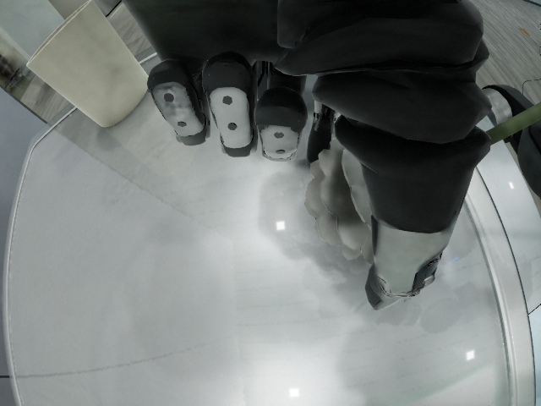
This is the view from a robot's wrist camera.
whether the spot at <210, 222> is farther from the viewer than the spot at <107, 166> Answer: no
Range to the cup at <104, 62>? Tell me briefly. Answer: I'd estimate 6.2 in.
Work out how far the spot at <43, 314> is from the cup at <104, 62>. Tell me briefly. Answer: Around 9.6 in.
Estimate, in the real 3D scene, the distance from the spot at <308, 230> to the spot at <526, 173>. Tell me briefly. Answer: That's roughly 14.1 in.
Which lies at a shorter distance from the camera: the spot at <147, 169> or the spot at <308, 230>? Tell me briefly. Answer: The spot at <308, 230>, I think.
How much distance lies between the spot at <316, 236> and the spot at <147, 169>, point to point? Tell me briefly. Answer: Roughly 5.2 in in a straight line.
